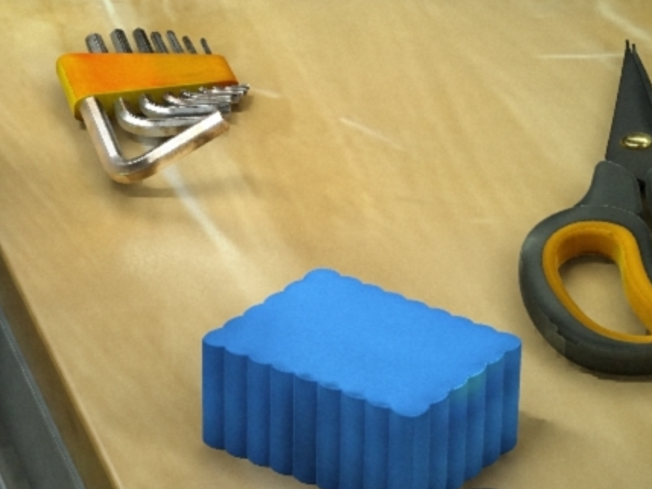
what is distance of point x=251, y=304 to the camera
Measure in centimetres. Tell me briefly.
=> About 84.4 centimetres.
From the camera's point of view, which is nearer: point x=300, y=378 or point x=55, y=228? Answer in a sentence.
=> The closer one is point x=300, y=378.
Estimate the distance from the camera to the blue block seen at x=357, y=369. Measure in centimetres. Answer in a sentence.
=> The camera is 75.7 centimetres from the blue block seen at x=357, y=369.
Report the depth value at point x=300, y=322. Measure in centimetres. Answer in a sentence.
=> I'd estimate 77.7 centimetres.
